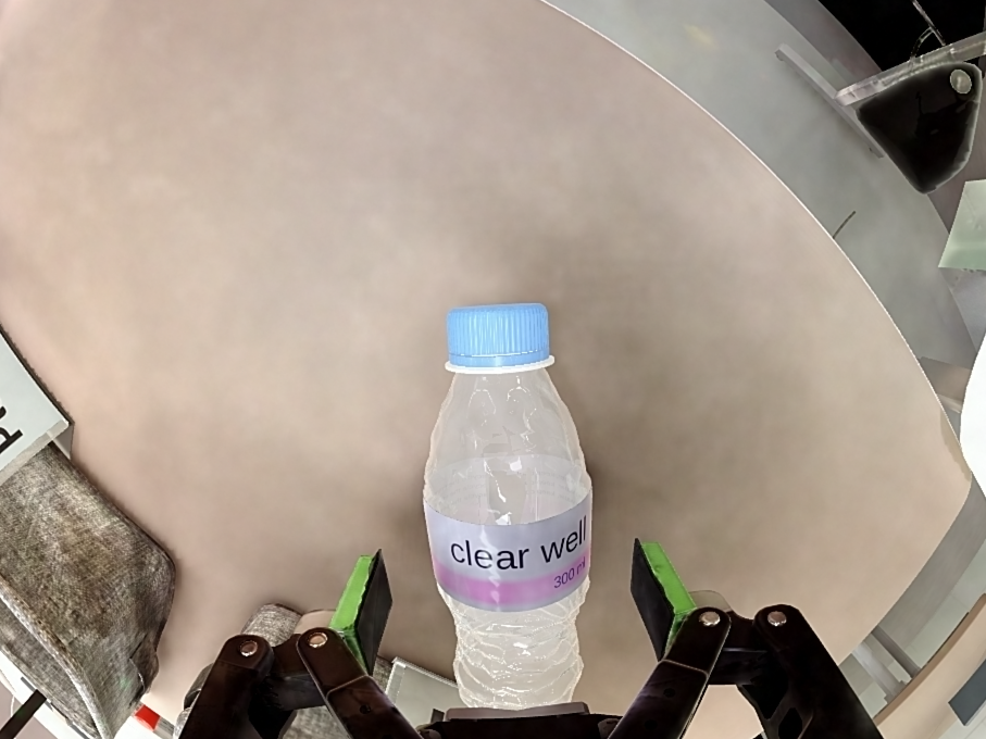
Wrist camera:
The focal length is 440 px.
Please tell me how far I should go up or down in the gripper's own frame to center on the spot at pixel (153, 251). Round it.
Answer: Up: 12cm.
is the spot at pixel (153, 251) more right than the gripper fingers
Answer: Nope.
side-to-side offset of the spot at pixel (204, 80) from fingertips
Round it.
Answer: Left: 13cm.
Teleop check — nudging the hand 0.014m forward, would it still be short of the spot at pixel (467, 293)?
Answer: Yep.
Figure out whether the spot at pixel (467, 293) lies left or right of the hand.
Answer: Left.
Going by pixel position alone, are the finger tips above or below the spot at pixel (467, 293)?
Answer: Below.
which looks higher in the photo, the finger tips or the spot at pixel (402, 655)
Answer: The finger tips.
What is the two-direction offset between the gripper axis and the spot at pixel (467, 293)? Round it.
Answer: Left: 1cm, then up: 9cm.
